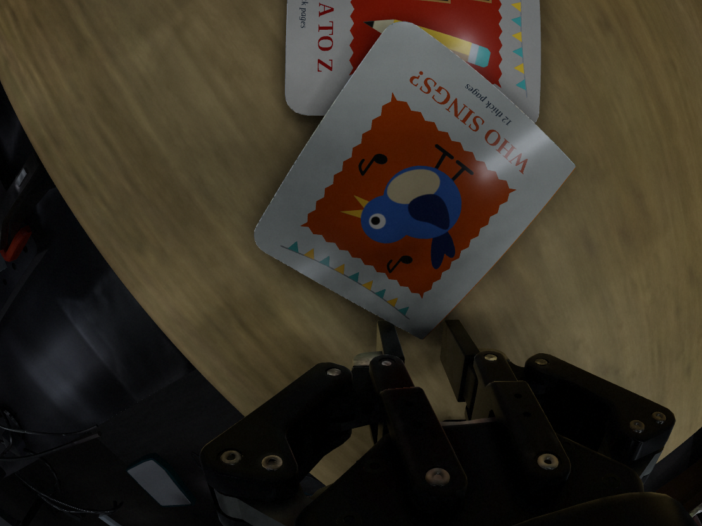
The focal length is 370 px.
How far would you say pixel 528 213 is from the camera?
130 mm

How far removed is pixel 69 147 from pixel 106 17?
0.067 meters

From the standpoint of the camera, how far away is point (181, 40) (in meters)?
0.124

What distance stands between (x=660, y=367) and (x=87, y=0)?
1.341 feet

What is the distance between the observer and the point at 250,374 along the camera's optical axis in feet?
0.602

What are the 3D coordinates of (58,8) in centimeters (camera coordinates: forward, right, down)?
(11.1, -14.8, -12.9)

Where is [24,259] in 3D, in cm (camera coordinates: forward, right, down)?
(19.5, -24.0, -0.1)

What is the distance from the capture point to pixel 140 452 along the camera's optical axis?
1306 millimetres

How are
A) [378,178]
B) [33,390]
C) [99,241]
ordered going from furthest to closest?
[33,390]
[99,241]
[378,178]

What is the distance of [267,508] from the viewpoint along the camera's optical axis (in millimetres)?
68

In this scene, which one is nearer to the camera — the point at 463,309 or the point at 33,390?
the point at 463,309

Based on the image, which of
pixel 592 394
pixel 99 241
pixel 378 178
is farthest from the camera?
pixel 99 241

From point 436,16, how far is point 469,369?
5.15 inches

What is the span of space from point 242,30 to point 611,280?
215 mm

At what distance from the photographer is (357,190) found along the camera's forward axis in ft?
0.415

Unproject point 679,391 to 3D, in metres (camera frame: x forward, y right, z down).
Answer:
(0.200, 0.266, 0.106)

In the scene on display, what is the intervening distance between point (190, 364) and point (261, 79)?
197mm

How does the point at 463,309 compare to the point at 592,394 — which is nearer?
the point at 592,394

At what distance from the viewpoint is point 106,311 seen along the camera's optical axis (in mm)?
224

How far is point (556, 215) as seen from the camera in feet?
0.497

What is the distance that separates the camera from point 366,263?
141 millimetres

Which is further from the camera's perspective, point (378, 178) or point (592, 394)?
point (378, 178)

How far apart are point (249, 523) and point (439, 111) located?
0.132 m
